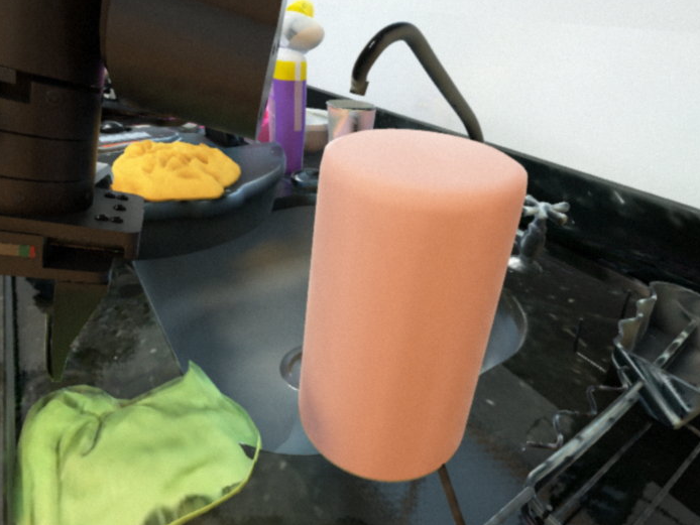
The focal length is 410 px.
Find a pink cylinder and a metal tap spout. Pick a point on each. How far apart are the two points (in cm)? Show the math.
Pink cylinder: pixel (382, 253), depth ≈ 11.6 cm
Metal tap spout: pixel (372, 54), depth ≈ 37.3 cm
Difference across the image ≈ 18.4 cm
Depth difference = 37.3 - 11.6 = 25.7 cm
Distance = √(difference across the image² + depth difference²) = √(18.4² + 25.7²) = 31.6 cm
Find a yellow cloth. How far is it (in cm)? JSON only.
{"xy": [177, 182], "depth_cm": 40.3}
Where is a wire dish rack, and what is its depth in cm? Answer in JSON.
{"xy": [595, 432], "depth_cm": 24.6}
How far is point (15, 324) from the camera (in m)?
0.34
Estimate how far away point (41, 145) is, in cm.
16.6
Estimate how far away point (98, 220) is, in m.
0.19
